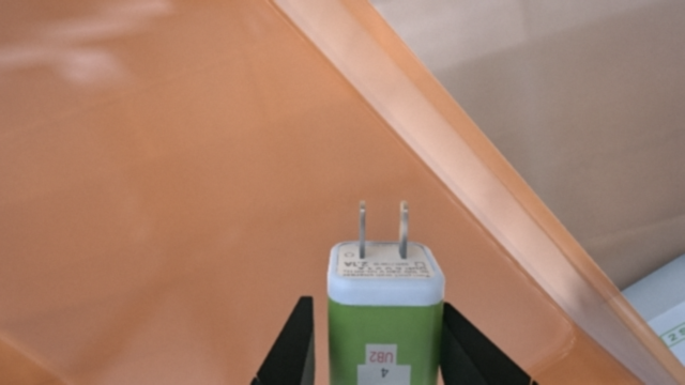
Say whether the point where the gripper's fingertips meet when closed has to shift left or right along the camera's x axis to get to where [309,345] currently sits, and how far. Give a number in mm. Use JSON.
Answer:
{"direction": "left", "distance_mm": 21}

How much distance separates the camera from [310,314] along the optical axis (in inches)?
4.07

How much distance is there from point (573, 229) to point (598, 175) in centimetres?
2.0

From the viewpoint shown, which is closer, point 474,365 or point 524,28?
point 474,365

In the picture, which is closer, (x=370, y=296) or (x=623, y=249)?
(x=370, y=296)

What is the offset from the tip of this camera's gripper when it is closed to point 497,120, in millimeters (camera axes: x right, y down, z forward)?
(36, -61, 1)

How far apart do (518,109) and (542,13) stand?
27mm

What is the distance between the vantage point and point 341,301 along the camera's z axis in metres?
0.10

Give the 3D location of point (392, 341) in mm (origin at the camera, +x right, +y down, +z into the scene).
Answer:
(14, 41, 100)

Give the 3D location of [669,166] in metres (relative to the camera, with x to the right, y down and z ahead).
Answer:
(0.105, -0.008, 0.119)

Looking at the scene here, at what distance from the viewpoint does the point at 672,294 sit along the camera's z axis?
4.75 inches

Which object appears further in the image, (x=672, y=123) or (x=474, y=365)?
(x=672, y=123)

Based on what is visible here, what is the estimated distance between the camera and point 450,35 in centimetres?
10.8

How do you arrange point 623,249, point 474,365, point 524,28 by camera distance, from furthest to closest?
1. point 623,249
2. point 524,28
3. point 474,365

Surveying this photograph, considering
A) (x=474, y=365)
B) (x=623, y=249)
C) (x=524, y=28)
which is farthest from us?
(x=623, y=249)

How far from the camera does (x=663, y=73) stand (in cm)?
11.0

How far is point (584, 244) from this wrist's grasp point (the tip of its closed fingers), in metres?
0.08

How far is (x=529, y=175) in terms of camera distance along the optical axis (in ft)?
0.40

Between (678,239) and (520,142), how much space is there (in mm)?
67

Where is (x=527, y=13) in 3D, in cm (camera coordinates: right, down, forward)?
(5.3, -5.1, 10.6)

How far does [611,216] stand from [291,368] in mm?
115

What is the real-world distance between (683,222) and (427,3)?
0.372ft

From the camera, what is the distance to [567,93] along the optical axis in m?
0.11

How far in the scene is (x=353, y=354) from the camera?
0.10 m

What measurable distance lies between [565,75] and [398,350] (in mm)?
94

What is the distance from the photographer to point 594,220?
126 millimetres
